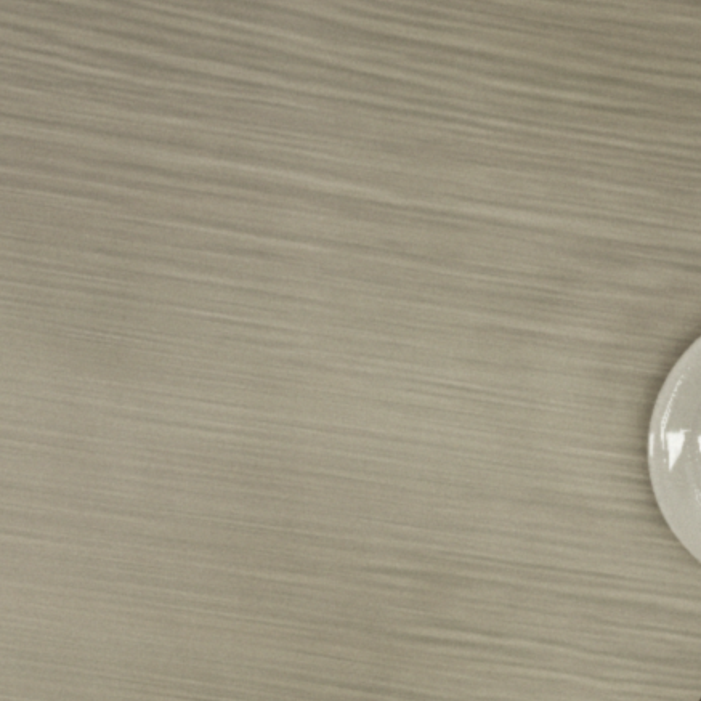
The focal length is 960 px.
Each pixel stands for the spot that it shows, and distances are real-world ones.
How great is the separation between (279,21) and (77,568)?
6.37 inches

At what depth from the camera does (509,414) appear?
0.273m

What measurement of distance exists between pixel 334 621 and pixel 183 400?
0.076 meters

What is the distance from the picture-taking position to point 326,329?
266mm

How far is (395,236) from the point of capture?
0.866ft

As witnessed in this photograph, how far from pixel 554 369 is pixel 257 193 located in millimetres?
96

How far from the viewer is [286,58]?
0.255 m

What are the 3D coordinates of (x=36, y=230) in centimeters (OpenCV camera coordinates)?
(-8.6, -3.3, 25.6)

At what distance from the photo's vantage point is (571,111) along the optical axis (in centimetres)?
26.4

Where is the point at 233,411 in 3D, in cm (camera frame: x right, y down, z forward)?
(-3.3, 1.7, 26.6)

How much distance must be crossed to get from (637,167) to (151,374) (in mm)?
146

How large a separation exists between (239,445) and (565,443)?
0.091 meters

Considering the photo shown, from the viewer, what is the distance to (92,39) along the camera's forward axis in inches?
9.86

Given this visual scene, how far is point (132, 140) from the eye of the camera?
255 mm

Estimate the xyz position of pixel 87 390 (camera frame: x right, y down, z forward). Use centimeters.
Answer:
(-7.3, 1.1, 26.2)

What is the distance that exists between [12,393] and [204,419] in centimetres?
5.4

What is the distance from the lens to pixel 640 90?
0.868 feet

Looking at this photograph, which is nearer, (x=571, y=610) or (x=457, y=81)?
(x=457, y=81)

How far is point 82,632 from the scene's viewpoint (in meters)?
0.271
